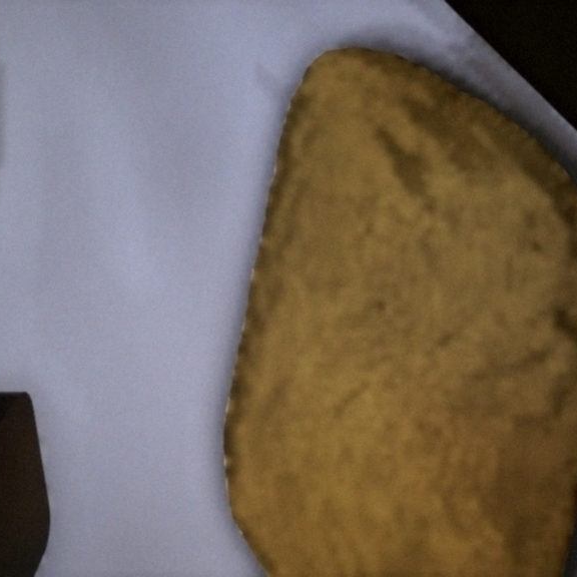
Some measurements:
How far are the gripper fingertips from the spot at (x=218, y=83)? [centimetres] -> 7.0 centimetres
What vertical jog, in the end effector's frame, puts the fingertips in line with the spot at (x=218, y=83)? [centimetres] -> up by 3.5 centimetres
